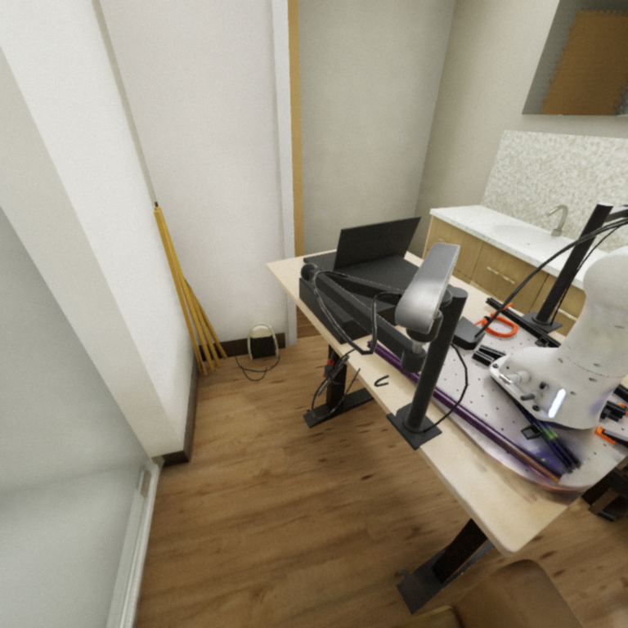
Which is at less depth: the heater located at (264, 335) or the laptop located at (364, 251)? The laptop.
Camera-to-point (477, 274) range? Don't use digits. One hundred seventy-four centimetres.
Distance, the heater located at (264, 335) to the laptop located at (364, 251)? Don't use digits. One hundred centimetres.
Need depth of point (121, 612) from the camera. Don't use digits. Ninety-four centimetres.
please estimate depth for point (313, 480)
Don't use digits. One hundred thirty-three centimetres.
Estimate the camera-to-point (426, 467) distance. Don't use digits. One hundred thirty-eight centimetres.
